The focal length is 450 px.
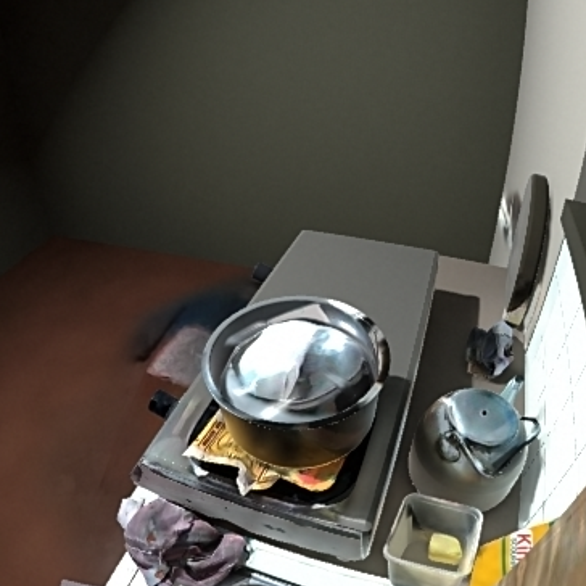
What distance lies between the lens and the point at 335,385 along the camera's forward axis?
0.506 m

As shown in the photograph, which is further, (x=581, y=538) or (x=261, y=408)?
(x=261, y=408)

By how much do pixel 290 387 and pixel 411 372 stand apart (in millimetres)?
244

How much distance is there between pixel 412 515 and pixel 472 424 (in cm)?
15.0

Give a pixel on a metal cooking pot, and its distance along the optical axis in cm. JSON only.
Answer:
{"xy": [272, 351], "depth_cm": 55.4}

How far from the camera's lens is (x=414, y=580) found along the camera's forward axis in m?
0.466

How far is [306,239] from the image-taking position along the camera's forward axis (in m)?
1.007

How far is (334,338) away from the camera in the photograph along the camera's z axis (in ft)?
1.886

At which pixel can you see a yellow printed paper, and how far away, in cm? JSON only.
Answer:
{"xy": [208, 446], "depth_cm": 55.3}

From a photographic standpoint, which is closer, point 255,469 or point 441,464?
point 255,469

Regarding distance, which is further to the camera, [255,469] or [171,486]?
[171,486]

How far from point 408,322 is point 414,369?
0.108 m

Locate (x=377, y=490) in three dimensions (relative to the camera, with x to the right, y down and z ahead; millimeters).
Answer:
(102, 241, 509)

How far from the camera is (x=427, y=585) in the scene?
461 millimetres

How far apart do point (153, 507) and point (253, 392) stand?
0.270 m

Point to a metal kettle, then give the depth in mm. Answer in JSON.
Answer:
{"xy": [443, 461], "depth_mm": 559}

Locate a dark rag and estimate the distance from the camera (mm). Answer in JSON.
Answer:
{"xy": [490, 359], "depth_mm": 794}

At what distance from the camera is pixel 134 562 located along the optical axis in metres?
0.555

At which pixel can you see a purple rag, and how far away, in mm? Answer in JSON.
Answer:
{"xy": [168, 540], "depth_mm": 548}

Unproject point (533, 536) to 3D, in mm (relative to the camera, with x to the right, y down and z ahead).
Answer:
(280, 285, 422)

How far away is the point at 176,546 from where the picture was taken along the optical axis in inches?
21.55

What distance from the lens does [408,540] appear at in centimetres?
55.6
